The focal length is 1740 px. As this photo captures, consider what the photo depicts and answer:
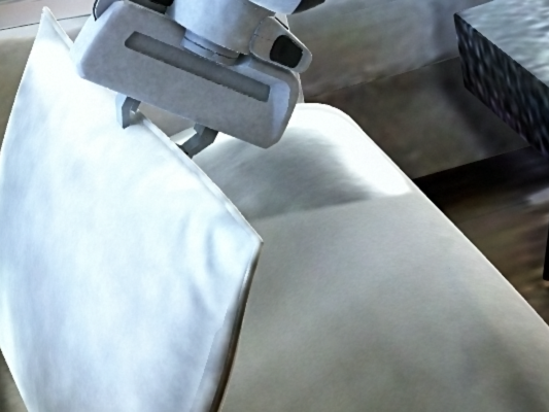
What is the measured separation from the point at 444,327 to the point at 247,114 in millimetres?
354

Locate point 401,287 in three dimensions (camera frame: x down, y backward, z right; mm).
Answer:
(84, -1800, 131)

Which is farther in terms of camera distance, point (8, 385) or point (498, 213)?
point (498, 213)

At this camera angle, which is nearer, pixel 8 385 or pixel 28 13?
pixel 8 385

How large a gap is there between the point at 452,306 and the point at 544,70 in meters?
0.549

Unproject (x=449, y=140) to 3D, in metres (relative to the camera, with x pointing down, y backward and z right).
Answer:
(-0.103, -2.753, 0.276)

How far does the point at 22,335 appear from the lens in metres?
1.544

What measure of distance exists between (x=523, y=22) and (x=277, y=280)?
2.097 ft

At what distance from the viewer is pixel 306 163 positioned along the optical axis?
2078mm

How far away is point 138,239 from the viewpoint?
137.8cm

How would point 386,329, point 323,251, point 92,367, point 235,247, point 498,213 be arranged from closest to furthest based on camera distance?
point 235,247 → point 92,367 → point 386,329 → point 323,251 → point 498,213

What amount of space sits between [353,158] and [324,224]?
0.166 meters

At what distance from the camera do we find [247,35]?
1.449 m

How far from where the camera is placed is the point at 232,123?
1503 millimetres

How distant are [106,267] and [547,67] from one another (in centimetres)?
96.8

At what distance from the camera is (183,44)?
145.6 centimetres

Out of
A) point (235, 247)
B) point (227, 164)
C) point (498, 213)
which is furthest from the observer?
point (498, 213)

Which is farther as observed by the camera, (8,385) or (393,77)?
(393,77)

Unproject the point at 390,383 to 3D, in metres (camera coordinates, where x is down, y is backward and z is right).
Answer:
(0.172, -1.689, 0.113)

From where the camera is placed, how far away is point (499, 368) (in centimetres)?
166.7

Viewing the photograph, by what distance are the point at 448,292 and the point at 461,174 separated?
3.732ft

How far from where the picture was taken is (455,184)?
2.878 m

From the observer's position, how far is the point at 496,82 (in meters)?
2.331
